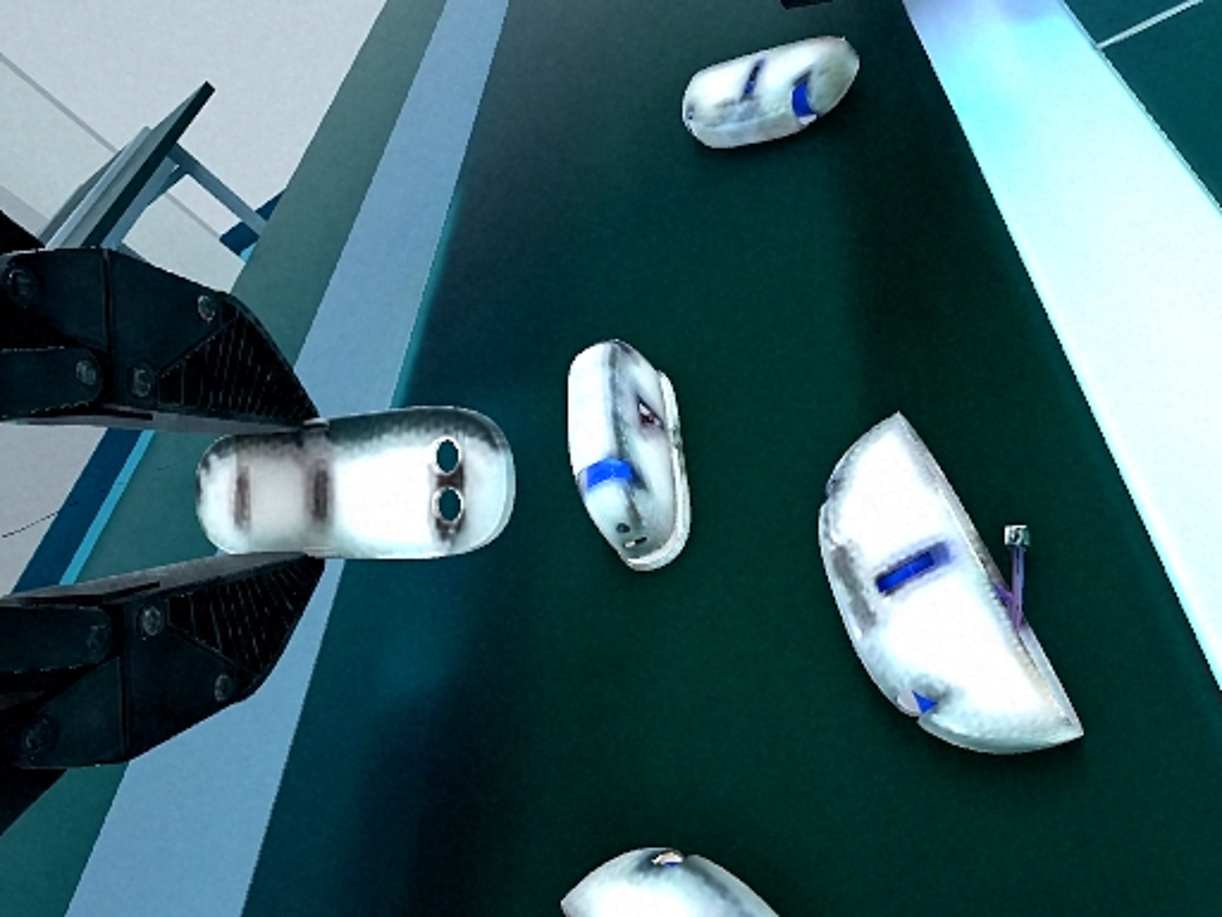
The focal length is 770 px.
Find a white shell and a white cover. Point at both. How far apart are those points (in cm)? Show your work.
White shell: pixel (636, 497), depth ≈ 26.0 cm
White cover: pixel (328, 493), depth ≈ 17.5 cm
Offset in the image plane ≈ 7.3 cm
Depth offset = 26.0 - 17.5 = 8.5 cm
Distance = √(offset in the image plane² + depth offset²) = √(7.3² + 8.5²) = 11.2 cm
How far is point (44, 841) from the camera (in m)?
0.415
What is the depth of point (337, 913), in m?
0.271
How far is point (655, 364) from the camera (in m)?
0.341
